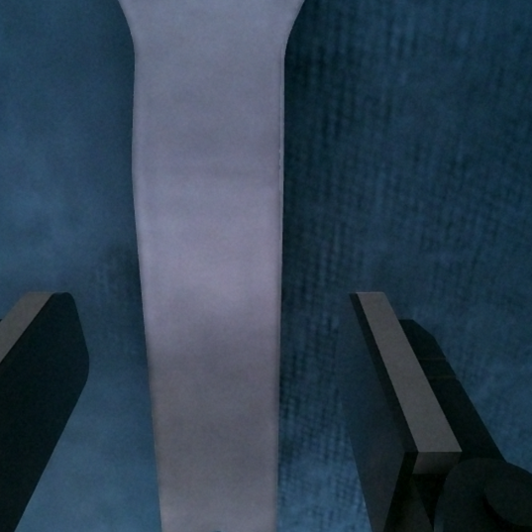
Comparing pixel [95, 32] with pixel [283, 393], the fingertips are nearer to pixel [283, 393].
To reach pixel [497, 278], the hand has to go right.
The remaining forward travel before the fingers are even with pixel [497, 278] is 2.4 cm.
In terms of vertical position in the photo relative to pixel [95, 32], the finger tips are further down.
